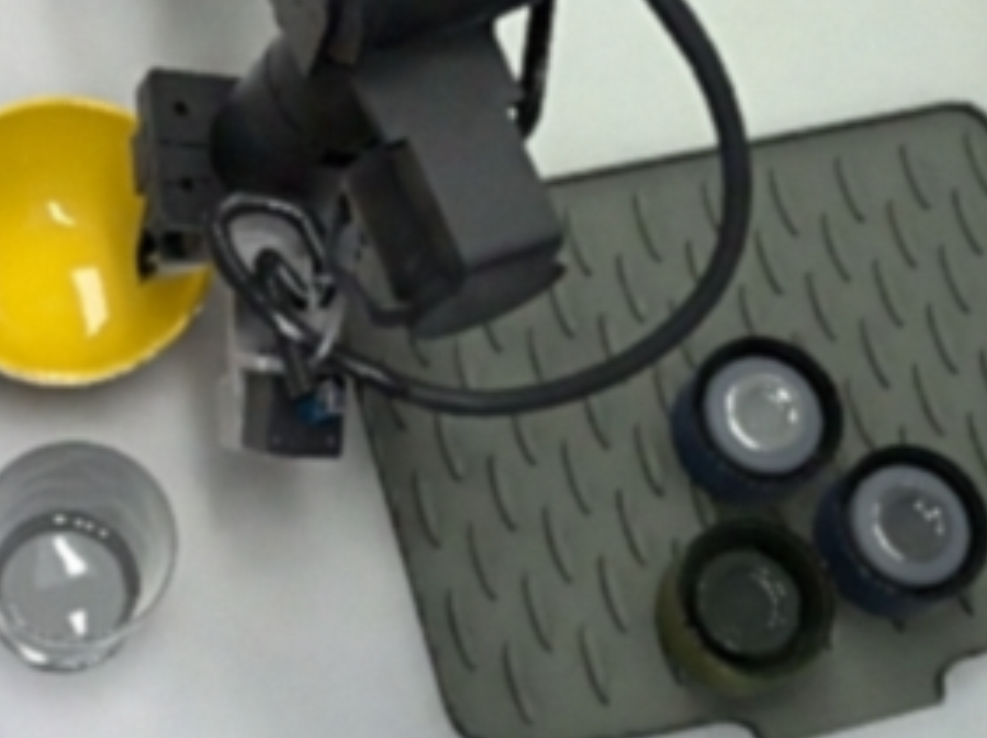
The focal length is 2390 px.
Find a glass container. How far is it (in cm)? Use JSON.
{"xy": [64, 596], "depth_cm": 90.9}
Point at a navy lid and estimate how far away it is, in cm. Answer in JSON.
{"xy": [768, 389], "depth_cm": 96.5}
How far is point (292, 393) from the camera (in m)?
0.817
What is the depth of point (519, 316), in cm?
99.8
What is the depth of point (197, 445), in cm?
95.2
